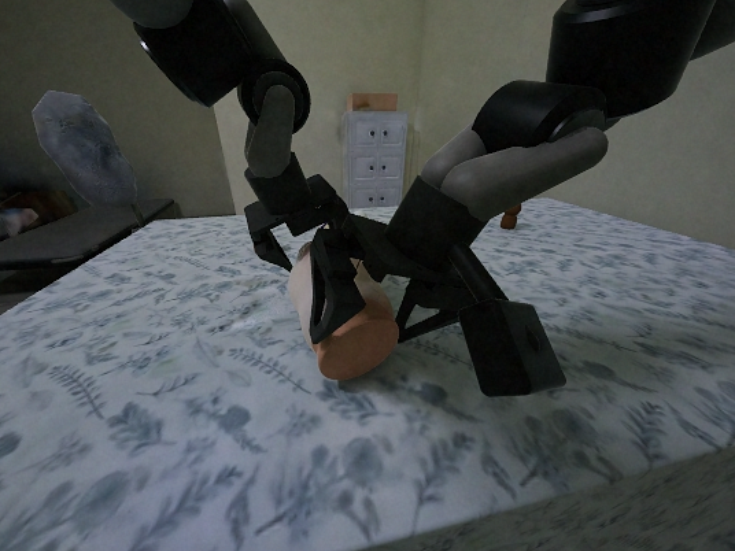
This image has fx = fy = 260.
Which is more close to camera, the brown box at (369, 104) or pixel (647, 66)?
=> pixel (647, 66)
How far back from pixel (339, 303) is the covered fan at (99, 150) along the optical axis?
=> 102.3 centimeters
Which is farther out, pixel (625, 37) or pixel (229, 80)?
=> pixel (229, 80)
With pixel (377, 344) as zero, what's the depth of pixel (390, 174)?
=> 141.3 centimeters
